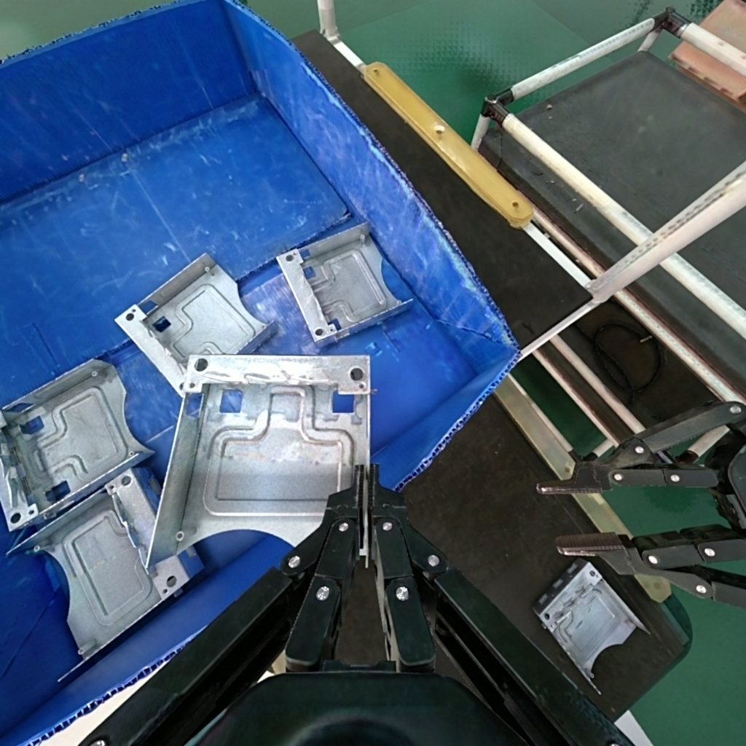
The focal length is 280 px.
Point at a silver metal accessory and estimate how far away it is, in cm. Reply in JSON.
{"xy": [274, 453], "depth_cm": 17.4}
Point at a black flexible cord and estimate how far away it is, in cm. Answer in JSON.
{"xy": [654, 341], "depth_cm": 95.6}
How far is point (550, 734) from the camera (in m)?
0.063
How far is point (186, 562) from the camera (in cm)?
23.6
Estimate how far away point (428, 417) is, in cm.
27.7
